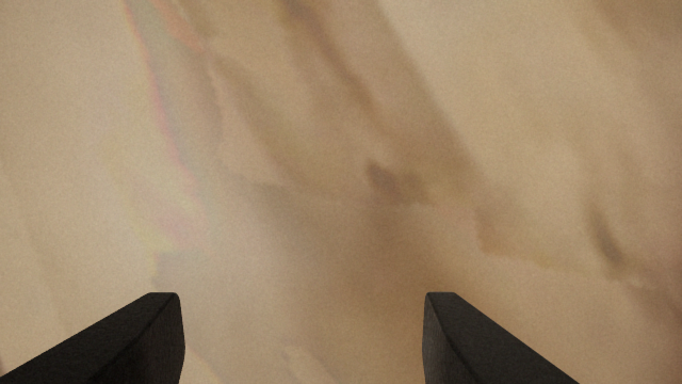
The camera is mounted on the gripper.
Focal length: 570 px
**what is distance of the point at 649,102 to the camera**
13.8 centimetres

**From this vantage point, how far off is the point at 156,162?**
15.0 centimetres

**Estimate the camera's range to the point at 225,216.**
14.7 centimetres

